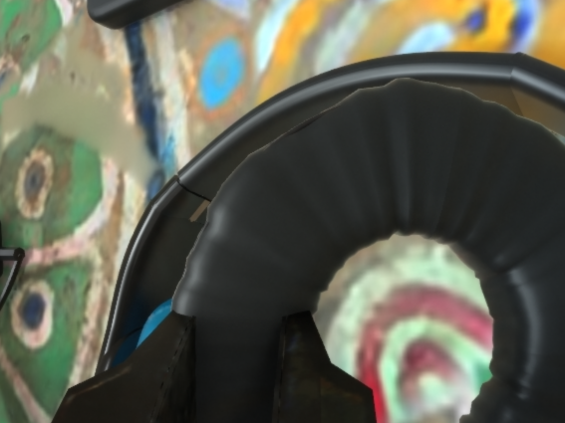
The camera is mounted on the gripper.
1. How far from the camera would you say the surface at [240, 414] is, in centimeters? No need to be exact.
9
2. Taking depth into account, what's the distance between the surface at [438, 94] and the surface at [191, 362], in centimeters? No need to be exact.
6
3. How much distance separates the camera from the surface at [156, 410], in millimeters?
65
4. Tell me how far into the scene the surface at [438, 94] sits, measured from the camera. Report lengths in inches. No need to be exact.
3
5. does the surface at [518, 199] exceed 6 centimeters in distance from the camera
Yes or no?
Yes
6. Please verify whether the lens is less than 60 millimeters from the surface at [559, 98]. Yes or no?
No
